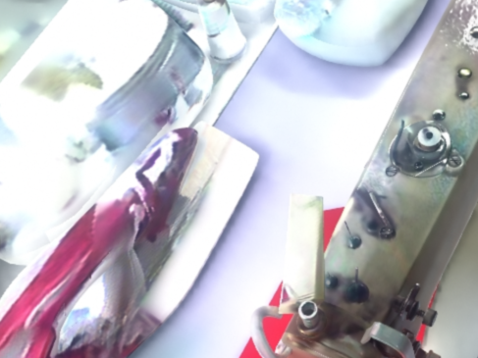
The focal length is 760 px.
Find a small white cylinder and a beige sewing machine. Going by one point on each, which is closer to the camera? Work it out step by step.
Small white cylinder: at (228, 34), depth ≈ 111.4 cm
Beige sewing machine: at (405, 191), depth ≈ 67.8 cm
Comparison: 67.8 < 111.4
Answer: beige sewing machine
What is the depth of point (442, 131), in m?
0.703
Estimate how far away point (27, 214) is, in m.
0.957
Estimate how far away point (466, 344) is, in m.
0.850
